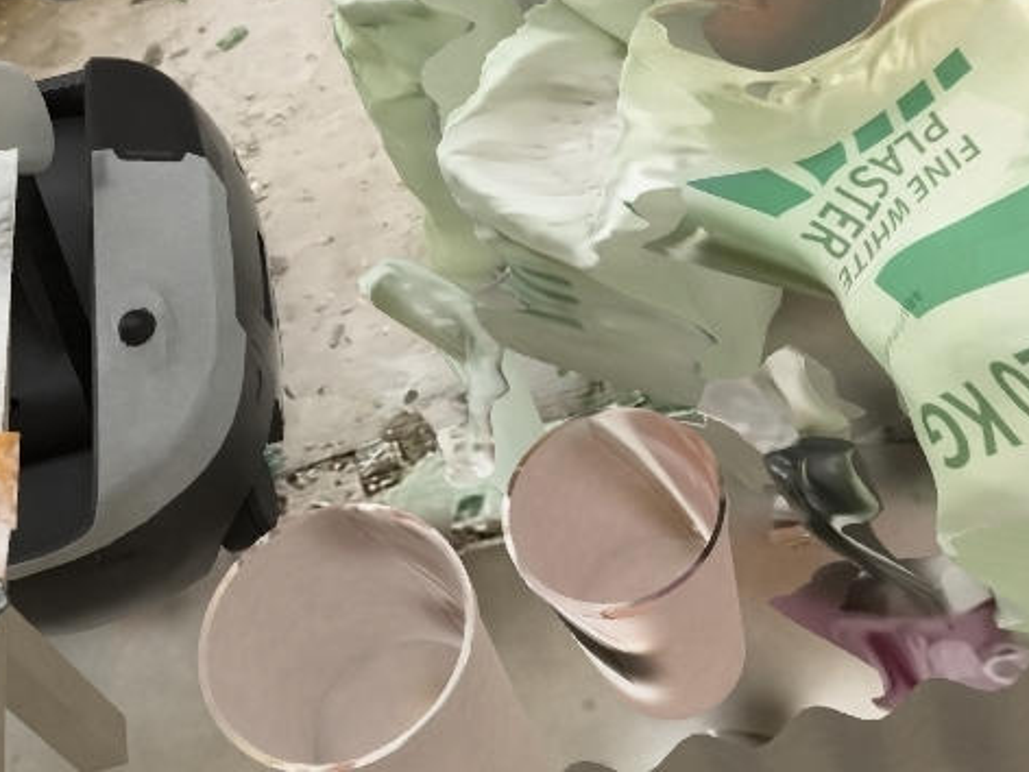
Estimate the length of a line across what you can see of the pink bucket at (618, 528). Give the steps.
Real size ≈ 21.9 cm
Edge pixels: (564, 623), (727, 492)
Apparent size = sqrt((727 - 564)^2 + (623 - 492)^2) = 209 px
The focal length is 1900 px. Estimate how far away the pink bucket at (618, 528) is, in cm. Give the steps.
Distance = focal length * real size / apparent size = 1900 * 21.9 / 209 = 199.1 cm
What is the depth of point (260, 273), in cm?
240.5
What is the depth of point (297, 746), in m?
1.789
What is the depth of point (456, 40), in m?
2.278
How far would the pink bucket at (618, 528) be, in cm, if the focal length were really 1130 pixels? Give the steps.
Distance = focal length * real size / apparent size = 1130 * 21.9 / 209 = 118.4 cm
